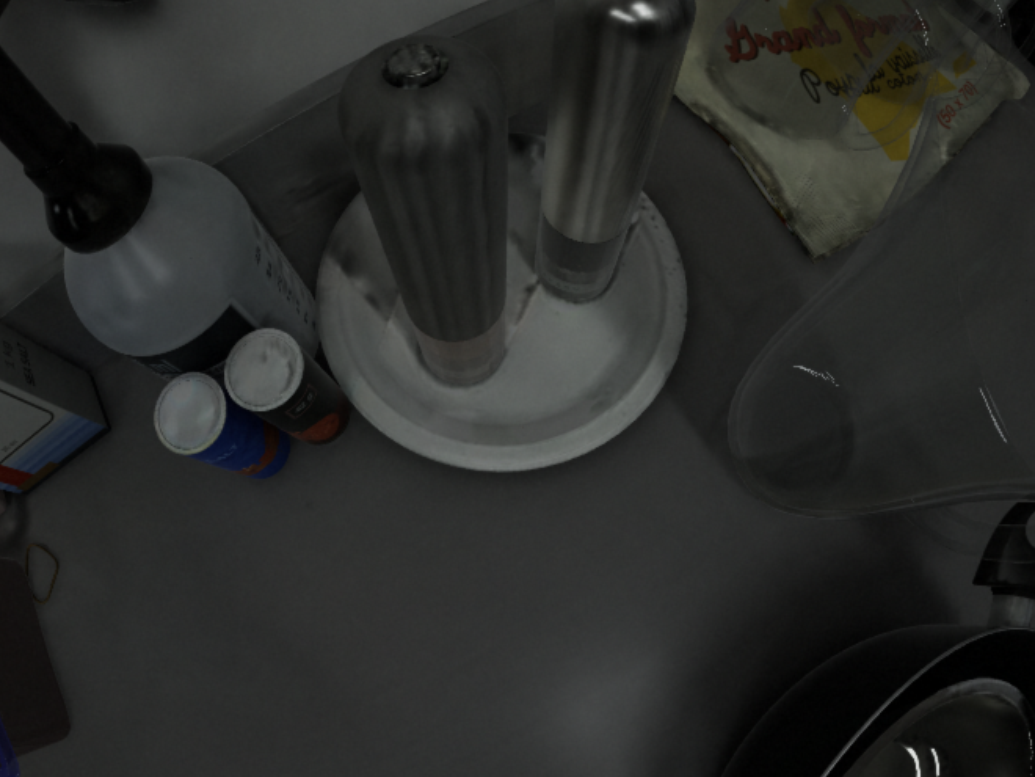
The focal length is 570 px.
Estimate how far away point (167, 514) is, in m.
0.325
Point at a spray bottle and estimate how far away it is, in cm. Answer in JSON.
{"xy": [132, 256], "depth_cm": 20.9}
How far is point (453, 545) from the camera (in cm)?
30.5
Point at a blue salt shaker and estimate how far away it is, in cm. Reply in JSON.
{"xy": [221, 435], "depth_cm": 25.0}
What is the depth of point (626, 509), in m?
0.302
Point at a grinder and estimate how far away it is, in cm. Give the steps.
Location: (474, 352)
Opposite edges: (422, 353), (504, 342)
Span in pixels = √((504 - 422)² + (353 - 342)²) = 83 px
Physical span ≈ 4.5 cm
Depth = focal length × physical span / span in pixels = 570 × 4.5 / 83 = 30.9 cm
